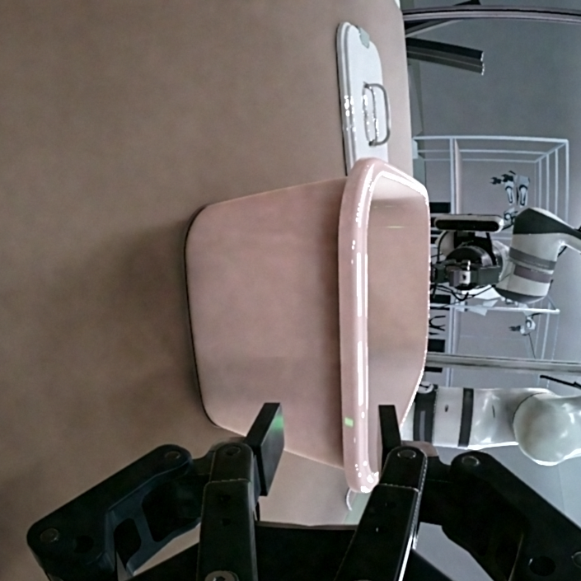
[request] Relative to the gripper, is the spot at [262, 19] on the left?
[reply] yes
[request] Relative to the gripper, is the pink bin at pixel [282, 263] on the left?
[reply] yes
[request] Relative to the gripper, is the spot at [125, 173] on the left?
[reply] yes
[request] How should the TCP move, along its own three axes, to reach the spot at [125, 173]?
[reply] 13.4 cm left, 12.0 cm up and 7.1 cm forward
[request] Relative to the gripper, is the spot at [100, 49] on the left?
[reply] yes
